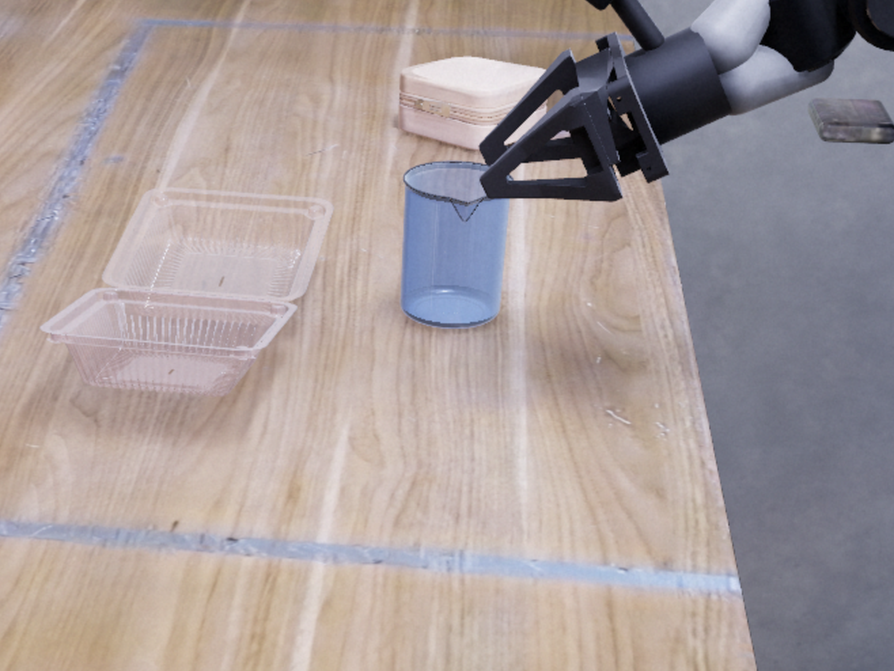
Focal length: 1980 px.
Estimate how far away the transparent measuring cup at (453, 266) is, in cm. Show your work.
Physical size ≈ 11.6 cm
Endpoints: (452, 328), (457, 160)
Size in the image = √((457 − 452)² + (328 − 160)²) = 168 px
Distance = focal length × physical size / size in the image = 1980 × 11.6 / 168 = 136.7 cm
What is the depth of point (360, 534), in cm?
108.1
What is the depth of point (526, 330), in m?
1.32
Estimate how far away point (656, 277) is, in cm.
140.1
